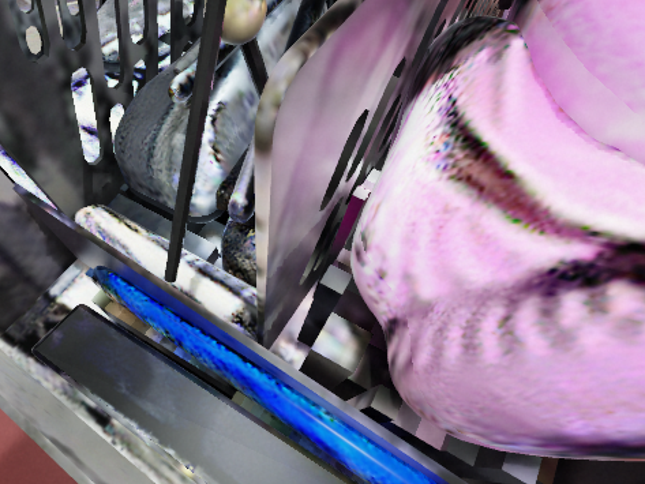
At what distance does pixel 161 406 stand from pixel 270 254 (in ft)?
0.178

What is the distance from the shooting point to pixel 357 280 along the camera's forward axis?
0.262ft

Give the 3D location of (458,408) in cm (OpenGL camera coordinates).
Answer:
(2.1, -2.8, -5.9)

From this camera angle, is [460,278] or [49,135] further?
[49,135]

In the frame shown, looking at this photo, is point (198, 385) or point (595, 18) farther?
point (198, 385)

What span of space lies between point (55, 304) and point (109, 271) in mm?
38

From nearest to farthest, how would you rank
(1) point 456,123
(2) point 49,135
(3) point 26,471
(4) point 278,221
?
1. (4) point 278,221
2. (1) point 456,123
3. (2) point 49,135
4. (3) point 26,471

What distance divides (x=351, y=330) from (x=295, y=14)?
115 mm

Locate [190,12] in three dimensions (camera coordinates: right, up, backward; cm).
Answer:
(-7.4, 11.8, -19.3)

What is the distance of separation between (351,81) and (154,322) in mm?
73

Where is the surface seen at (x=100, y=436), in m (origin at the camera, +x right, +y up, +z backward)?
(-0.067, -0.059, -0.084)

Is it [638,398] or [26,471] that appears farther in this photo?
[26,471]

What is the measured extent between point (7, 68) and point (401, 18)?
8.5 cm

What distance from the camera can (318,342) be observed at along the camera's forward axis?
82 millimetres

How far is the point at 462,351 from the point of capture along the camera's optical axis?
0.058 m

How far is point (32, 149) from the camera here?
84 millimetres

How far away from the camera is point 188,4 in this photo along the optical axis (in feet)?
0.631

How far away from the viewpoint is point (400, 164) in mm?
69

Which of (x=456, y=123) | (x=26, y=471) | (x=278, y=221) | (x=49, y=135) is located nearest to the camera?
(x=278, y=221)

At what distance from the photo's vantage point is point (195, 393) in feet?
0.250

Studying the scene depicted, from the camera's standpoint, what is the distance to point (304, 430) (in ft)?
0.241

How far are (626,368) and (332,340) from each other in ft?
0.160

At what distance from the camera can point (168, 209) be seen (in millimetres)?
113
